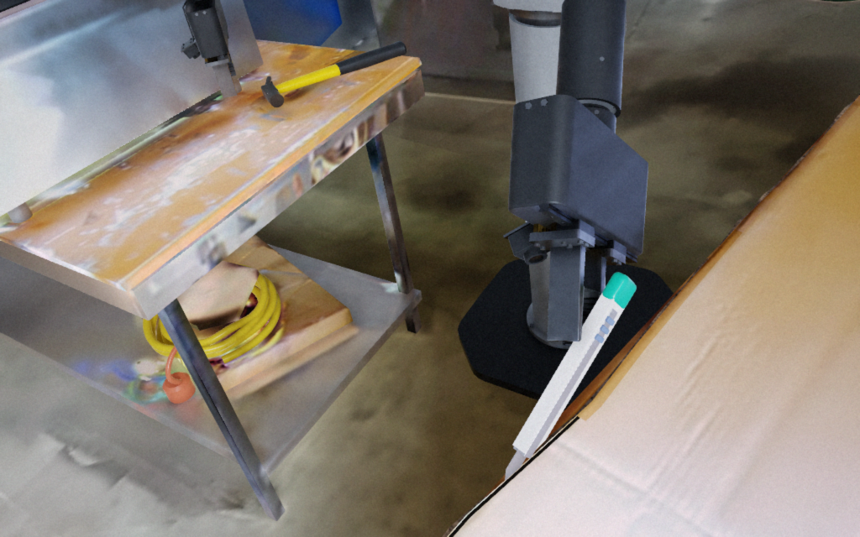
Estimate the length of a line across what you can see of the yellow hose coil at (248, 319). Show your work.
True size ≈ 22.4 cm
Edge pixels: (216, 356), (276, 289)
Apparent size = √((276 - 216)² + (356 - 289)²) = 90 px
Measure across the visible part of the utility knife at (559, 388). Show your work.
True size ≈ 14.1 cm
Edge pixels: (506, 479), (613, 299)
Apparent size = √((613 - 506)² + (479 - 299)²) = 209 px
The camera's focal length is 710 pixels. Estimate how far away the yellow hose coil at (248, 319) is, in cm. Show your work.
Distance from the camera = focal length · true size / apparent size = 710 · 22.4 / 90 = 176.7 cm
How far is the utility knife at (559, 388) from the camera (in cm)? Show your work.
Distance from the camera = focal length · true size / apparent size = 710 · 14.1 / 209 = 47.9 cm
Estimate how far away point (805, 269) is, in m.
0.595
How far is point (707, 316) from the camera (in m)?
0.570
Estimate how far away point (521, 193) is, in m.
0.462
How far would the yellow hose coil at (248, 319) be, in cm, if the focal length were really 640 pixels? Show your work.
Distance from the camera = focal length · true size / apparent size = 640 · 22.4 / 90 = 159.3 cm
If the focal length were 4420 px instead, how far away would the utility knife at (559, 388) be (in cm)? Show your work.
Distance from the camera = focal length · true size / apparent size = 4420 · 14.1 / 209 = 298.2 cm
